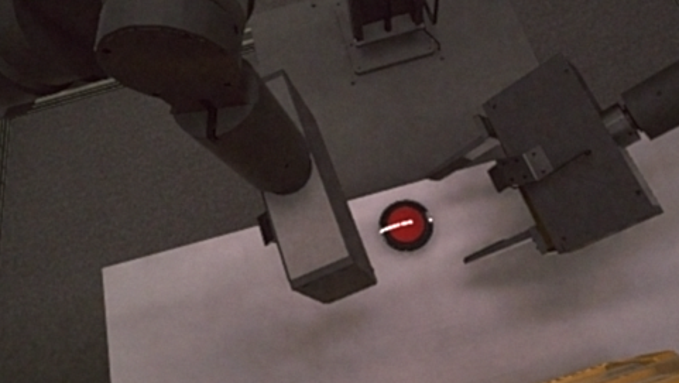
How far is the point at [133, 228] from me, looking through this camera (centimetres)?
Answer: 132.7 centimeters
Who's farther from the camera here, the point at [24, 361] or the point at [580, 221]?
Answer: The point at [24, 361]
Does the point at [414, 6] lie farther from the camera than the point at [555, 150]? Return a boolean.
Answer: True
